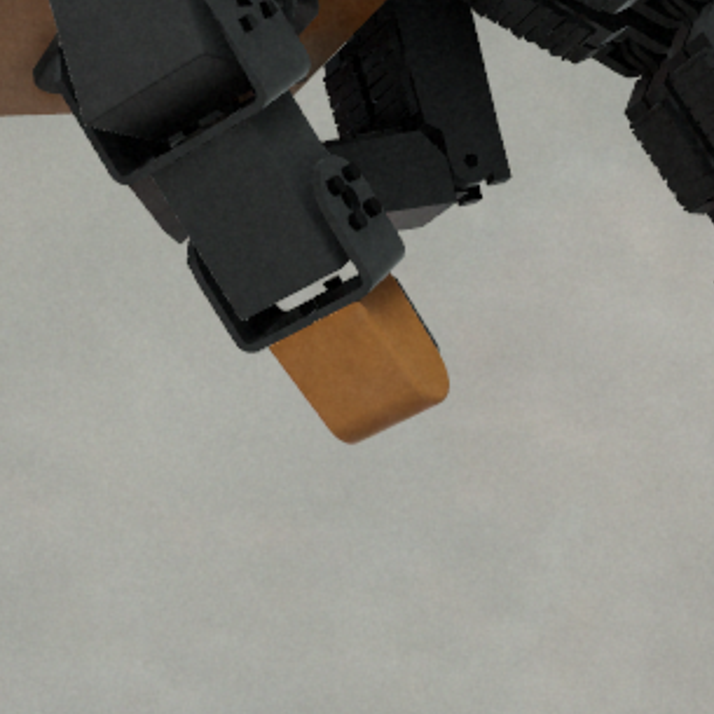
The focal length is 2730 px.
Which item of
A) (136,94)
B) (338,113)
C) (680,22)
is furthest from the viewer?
(338,113)

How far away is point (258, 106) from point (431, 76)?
14.5cm

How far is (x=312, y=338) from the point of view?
1.828 feet

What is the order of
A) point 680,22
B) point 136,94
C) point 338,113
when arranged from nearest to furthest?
point 136,94 < point 680,22 < point 338,113

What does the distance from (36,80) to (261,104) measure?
0.142 metres

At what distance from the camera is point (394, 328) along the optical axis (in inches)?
21.92

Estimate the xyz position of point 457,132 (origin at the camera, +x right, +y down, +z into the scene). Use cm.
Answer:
(2.5, -5.5, 67.6)

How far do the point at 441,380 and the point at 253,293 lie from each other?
0.141 ft

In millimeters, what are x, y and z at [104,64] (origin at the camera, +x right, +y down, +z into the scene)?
(-51, -58, 547)

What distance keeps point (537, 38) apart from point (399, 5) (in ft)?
0.115

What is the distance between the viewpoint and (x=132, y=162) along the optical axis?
1.844 feet

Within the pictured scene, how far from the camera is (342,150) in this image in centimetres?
66.5

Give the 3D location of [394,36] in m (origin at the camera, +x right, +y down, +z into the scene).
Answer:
(0.009, -0.079, 0.679)

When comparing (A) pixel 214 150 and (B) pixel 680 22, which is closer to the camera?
(A) pixel 214 150

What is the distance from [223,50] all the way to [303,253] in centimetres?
4.4

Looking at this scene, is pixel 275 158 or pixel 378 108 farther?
pixel 378 108

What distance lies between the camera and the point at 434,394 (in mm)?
559

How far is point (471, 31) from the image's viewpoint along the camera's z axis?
2.243 ft

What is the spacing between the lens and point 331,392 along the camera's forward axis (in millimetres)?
562

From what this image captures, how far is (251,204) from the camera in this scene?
1.802 ft

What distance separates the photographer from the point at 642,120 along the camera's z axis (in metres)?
0.677

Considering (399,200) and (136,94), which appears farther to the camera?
(399,200)

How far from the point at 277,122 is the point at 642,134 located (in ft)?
0.512
